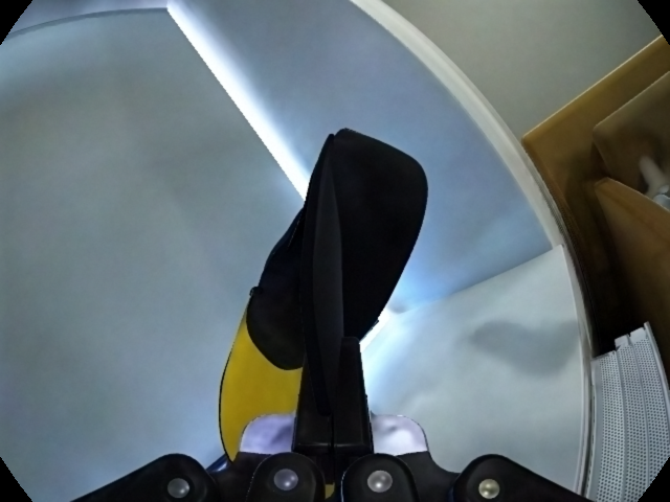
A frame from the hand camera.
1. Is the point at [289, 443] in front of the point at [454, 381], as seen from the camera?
yes
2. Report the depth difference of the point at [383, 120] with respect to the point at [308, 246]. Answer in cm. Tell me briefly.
Roughly 39.8 cm.
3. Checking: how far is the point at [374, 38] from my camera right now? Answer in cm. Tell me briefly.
Maybe 38.9 cm.
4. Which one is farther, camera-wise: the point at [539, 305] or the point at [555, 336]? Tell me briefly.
That's the point at [539, 305].
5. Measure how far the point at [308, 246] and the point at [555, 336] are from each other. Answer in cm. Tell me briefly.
I get 29.8 cm.
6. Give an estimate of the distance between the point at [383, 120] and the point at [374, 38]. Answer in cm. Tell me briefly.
Straight line: 16.7 cm.
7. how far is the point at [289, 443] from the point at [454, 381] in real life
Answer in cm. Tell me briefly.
The distance is about 30.5 cm.
